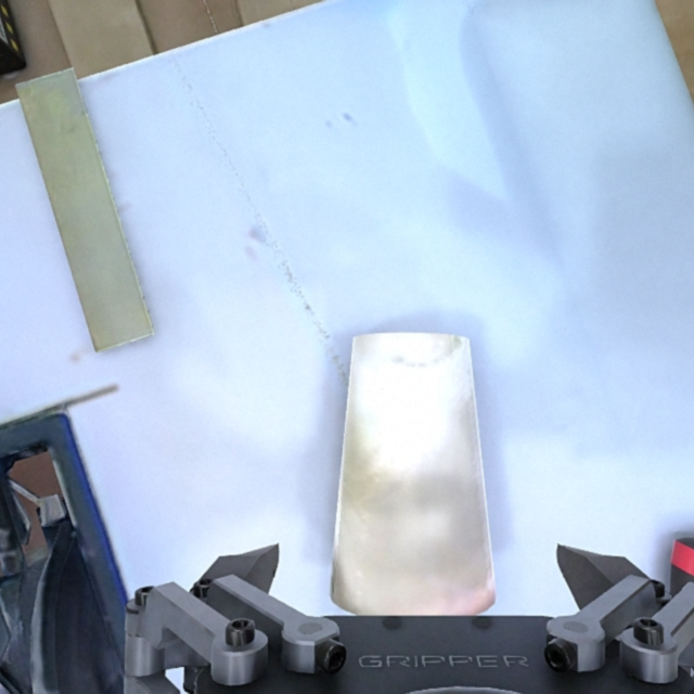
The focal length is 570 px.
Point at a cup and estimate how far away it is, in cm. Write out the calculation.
Pixel: (412, 500)
Endpoints: (340, 474), (483, 474)
Span in pixels = 483 − 340 = 143 px
Physical span ≈ 6.4 cm
Distance = focal length × physical span ÷ span in pixels = 570 × 6.4 ÷ 143 = 25.5 cm
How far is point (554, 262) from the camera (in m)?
0.311
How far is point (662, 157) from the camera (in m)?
0.316
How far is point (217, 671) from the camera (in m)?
0.102
